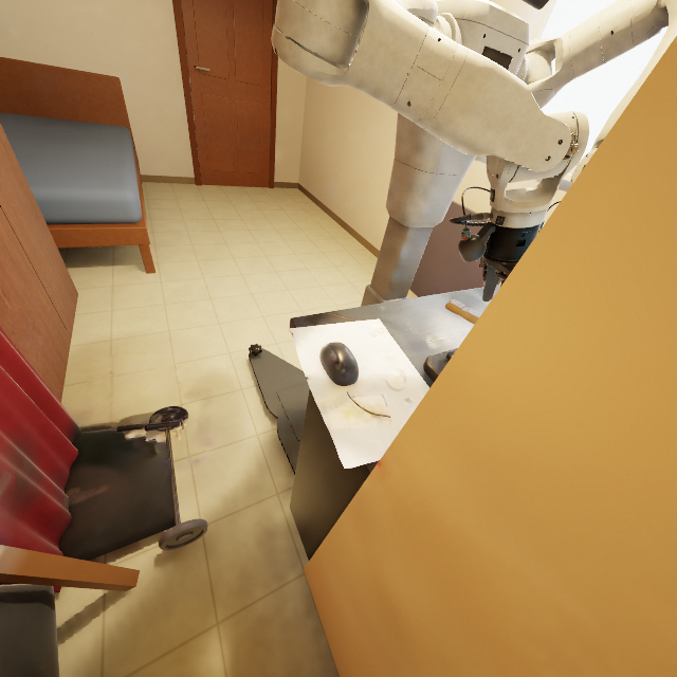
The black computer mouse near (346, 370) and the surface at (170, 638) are 88 cm apart.
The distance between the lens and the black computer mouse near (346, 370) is 50 cm.
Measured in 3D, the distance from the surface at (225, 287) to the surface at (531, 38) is 203 cm.
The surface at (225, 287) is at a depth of 198 cm.
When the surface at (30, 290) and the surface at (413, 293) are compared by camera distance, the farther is the surface at (413, 293).
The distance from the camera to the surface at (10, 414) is 75 cm.
